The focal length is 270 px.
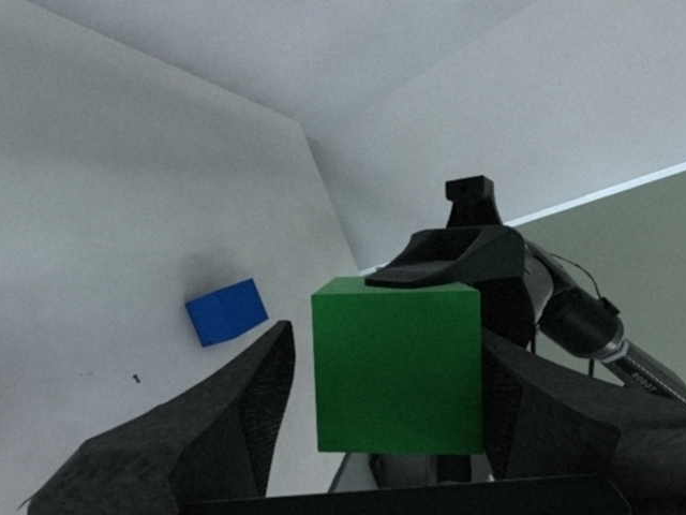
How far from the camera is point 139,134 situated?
30.1 centimetres

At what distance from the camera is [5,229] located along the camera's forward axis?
0.200m

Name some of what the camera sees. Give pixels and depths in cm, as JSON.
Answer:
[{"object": "green cube", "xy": [368, 342], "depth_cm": 7.9}, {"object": "blue cube", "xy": [215, 319], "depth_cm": 26.3}]

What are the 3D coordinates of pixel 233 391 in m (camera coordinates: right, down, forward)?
(-0.025, 0.031, 0.065)

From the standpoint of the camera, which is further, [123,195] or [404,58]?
[404,58]

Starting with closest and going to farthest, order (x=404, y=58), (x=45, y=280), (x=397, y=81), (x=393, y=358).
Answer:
(x=393, y=358) < (x=45, y=280) < (x=404, y=58) < (x=397, y=81)

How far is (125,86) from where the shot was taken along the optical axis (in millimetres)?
306

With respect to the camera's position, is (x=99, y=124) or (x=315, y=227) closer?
(x=99, y=124)

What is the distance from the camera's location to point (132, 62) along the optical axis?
1.055 ft

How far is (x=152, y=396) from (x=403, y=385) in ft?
0.823

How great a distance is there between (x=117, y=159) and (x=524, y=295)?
0.360 m

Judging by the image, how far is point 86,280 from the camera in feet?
0.741

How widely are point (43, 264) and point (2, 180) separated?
0.212 ft

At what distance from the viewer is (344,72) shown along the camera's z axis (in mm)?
510

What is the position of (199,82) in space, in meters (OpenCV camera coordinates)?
(-0.204, -0.253, 0.401)

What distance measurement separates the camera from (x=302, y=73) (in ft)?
1.552

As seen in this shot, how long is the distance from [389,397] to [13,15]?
414mm

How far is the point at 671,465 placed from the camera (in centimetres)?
4.2
